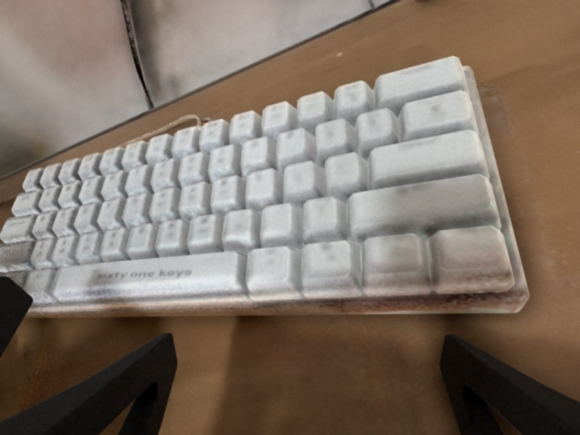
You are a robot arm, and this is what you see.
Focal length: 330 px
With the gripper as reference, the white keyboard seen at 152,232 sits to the left.
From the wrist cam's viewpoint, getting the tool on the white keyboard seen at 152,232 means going up.
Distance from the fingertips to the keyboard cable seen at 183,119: 202 millimetres.
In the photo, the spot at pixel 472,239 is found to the right of the gripper.
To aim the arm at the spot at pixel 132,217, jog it 92 millimetres to the left and 17 millimetres up.
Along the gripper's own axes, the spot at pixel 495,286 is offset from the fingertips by 60 millimetres to the right, 22 millimetres up and 5 millimetres forward.
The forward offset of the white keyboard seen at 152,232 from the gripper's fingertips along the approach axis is 63 millimetres.
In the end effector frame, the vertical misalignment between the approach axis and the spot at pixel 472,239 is 36 millimetres up.
